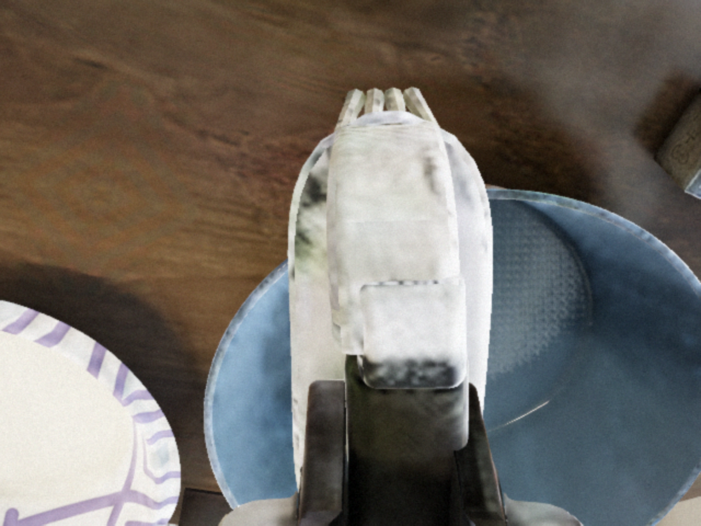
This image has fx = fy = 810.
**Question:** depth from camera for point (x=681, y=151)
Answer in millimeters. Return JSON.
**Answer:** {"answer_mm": 282}

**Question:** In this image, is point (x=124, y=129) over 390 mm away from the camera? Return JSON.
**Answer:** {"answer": false}

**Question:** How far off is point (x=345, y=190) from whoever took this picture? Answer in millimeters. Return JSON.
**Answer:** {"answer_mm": 122}

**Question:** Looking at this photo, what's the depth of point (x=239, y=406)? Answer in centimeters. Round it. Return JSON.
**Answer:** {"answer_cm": 29}

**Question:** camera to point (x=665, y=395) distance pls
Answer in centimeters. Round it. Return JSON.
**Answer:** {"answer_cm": 30}

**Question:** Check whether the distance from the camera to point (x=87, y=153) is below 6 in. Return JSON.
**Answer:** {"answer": false}

